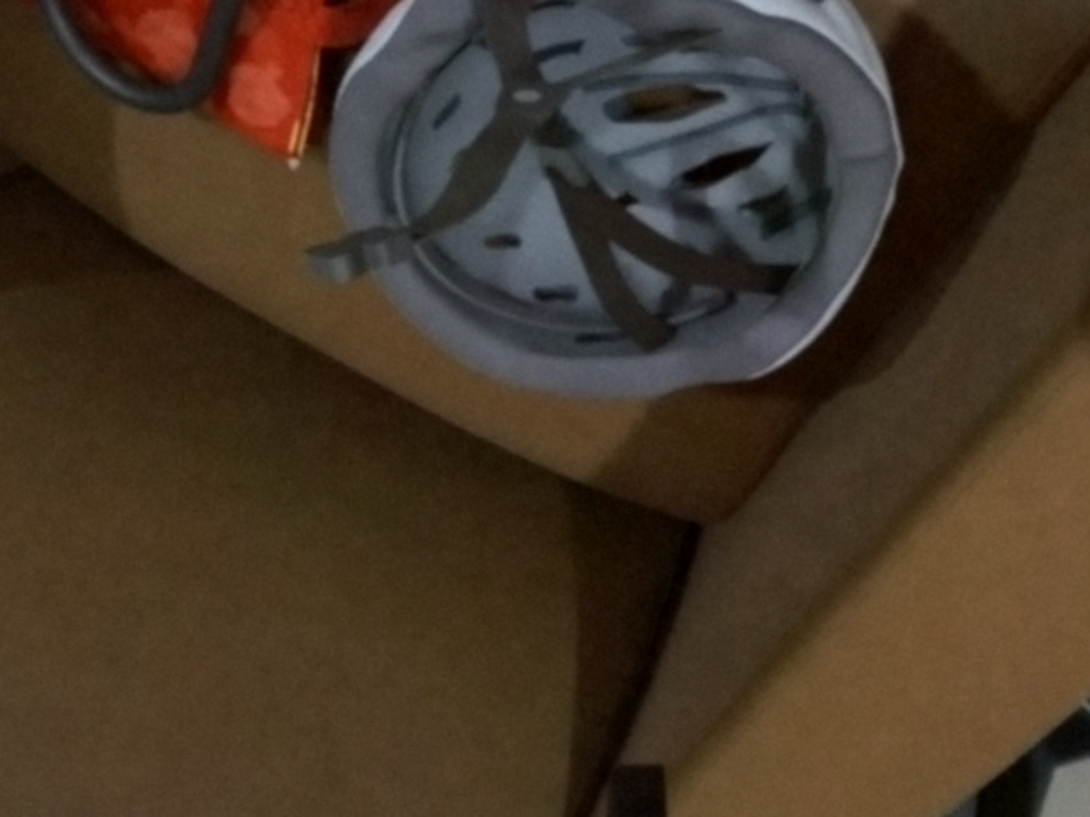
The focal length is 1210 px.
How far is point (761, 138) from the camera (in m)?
0.56
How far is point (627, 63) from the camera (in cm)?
41.8
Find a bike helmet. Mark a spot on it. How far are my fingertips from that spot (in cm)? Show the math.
Where the fingertips would meet: pixel (894, 811), depth ~ 16.3 cm
Bike helmet: pixel (480, 159), depth ~ 37.4 cm
Ahead = object depth - fingertip depth = 37.4 - 16.3 = 21.1 cm
Right of the fingertips ~ -8.9 cm
Down from the fingertips ~ -13.7 cm
Straight-line distance = sqrt(ahead**2 + right**2 + down**2) = sqrt(21.1**2 + (-8.9)**2 + (-13.7)**2) = 26.7 cm
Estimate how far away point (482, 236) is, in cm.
59.2
